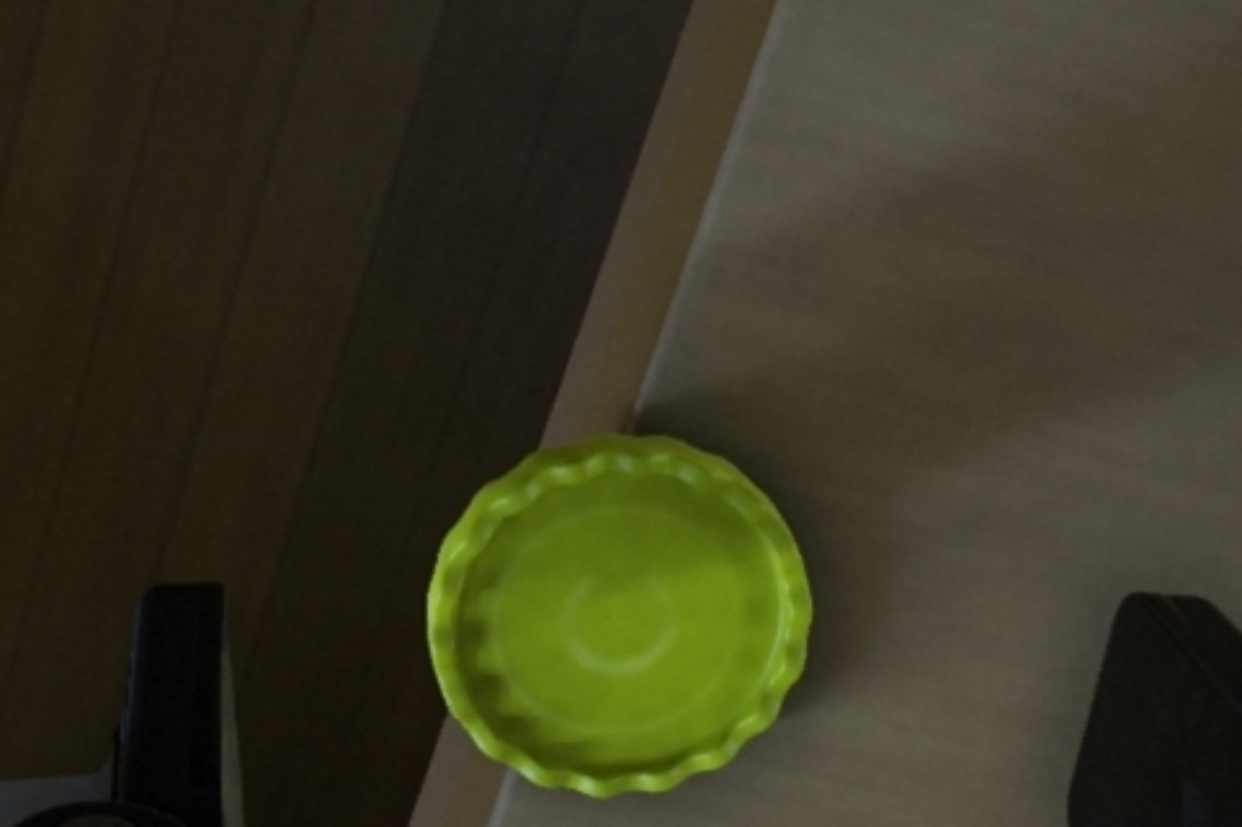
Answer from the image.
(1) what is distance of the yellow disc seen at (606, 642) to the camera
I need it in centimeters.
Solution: Maybe 18.6 centimeters.
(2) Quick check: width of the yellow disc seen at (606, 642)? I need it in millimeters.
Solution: 32 millimeters or so.
